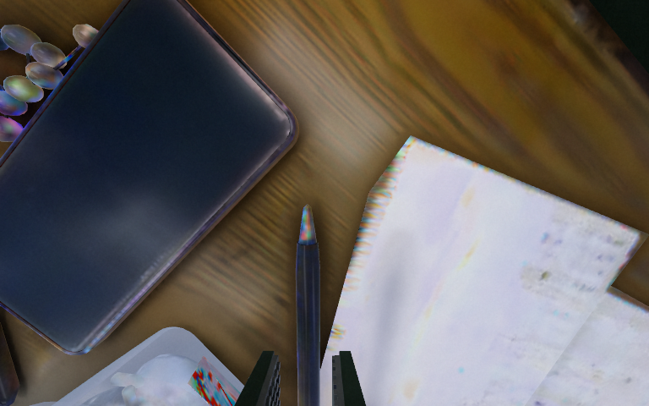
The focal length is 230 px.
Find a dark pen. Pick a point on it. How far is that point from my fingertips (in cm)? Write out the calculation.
Where the fingertips would meet: pixel (306, 384), depth ~ 9.3 cm
Dark pen: pixel (309, 341), depth ~ 11.4 cm
Ahead = object depth - fingertip depth = 11.4 - 9.3 = 2.1 cm
Right of the fingertips ~ 0.0 cm
Down from the fingertips ~ -0.5 cm
Straight-line distance = sqrt(ahead**2 + right**2 + down**2) = sqrt(2.1**2 + 0.0**2 + (-0.5)**2) = 2.2 cm
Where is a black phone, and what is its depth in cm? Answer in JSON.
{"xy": [188, 104], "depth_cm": 9.7}
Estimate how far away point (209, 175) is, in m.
0.102
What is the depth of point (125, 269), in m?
0.109
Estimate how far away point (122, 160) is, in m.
0.100
